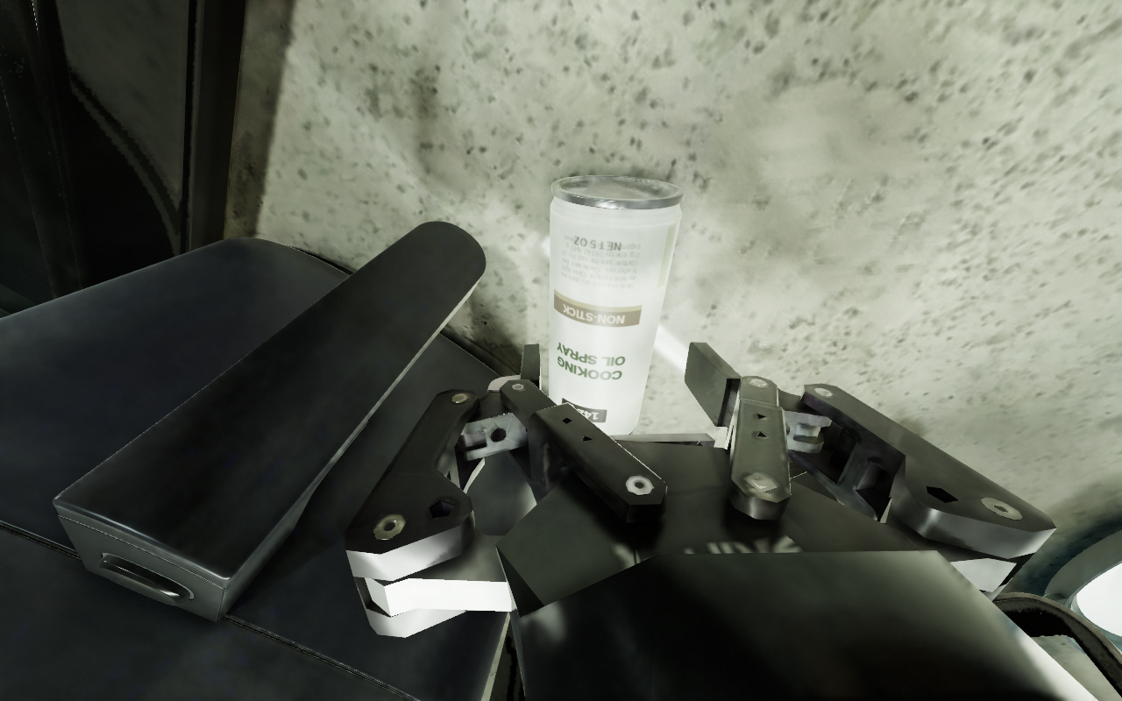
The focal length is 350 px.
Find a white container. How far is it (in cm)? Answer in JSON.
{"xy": [618, 229], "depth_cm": 12.3}
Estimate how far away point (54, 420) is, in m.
0.10
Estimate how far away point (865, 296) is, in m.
0.17
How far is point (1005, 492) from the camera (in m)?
0.08
